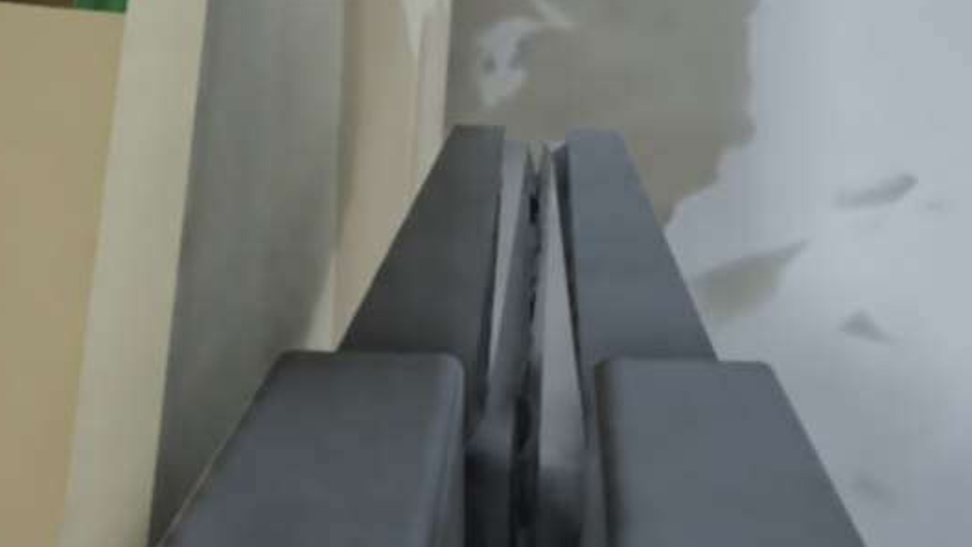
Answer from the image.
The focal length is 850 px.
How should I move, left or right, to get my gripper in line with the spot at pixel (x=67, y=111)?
I'd say left.
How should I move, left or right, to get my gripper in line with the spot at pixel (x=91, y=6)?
I'd say left.
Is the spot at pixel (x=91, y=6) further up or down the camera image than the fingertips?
In the camera image, the spot at pixel (x=91, y=6) appears further up.
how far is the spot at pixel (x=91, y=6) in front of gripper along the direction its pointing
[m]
I'd say 0.221 m.
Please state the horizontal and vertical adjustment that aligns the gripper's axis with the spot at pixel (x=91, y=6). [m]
To line the gripper up with the spot at pixel (x=91, y=6) in its own frame, it should move 0.152 m to the left and 0.028 m down.
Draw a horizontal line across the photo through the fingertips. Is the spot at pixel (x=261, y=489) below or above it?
The spot at pixel (x=261, y=489) appears below the fingertips in the photo.
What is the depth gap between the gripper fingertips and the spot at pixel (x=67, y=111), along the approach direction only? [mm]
About 77 mm, forward only.
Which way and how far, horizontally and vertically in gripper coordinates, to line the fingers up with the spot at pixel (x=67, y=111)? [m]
It's 0.084 m to the left and 0.016 m down in the gripper's frame.
